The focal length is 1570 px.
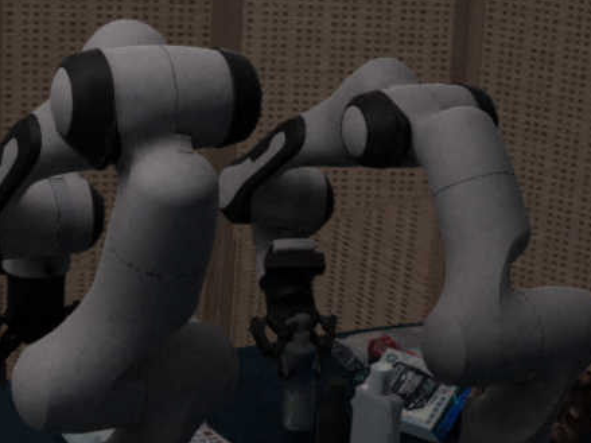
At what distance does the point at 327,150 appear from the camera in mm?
2225

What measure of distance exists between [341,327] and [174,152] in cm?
197.4

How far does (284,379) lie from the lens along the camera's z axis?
234.9 centimetres

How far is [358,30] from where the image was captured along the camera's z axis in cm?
330.5

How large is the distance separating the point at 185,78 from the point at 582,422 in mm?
1133

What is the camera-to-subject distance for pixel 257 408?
8.247 feet

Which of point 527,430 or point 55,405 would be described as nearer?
point 55,405

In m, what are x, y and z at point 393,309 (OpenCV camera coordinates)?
(0.219, 0.195, 3.511)

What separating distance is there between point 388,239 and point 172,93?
1.929 meters

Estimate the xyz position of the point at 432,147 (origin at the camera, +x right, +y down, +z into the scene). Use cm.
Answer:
(17.3, -9.3, 197.8)

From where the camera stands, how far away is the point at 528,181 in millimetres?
3334

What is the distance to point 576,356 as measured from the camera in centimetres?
192.7

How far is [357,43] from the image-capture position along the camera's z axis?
10.872 ft

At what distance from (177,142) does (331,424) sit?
80.2 centimetres

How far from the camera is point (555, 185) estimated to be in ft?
10.819

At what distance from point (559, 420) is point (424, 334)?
2.088ft

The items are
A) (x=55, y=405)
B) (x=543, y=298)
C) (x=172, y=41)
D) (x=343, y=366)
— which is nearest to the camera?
(x=55, y=405)

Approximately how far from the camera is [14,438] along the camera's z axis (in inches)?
92.73

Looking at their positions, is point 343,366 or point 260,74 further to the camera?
point 260,74

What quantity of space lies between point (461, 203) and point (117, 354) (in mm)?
513

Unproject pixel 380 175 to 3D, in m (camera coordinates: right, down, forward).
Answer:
(0.184, -0.099, 3.411)

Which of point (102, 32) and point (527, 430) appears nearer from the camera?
point (102, 32)

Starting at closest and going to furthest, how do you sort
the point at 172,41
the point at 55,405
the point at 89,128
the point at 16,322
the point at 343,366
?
the point at 89,128, the point at 55,405, the point at 16,322, the point at 343,366, the point at 172,41
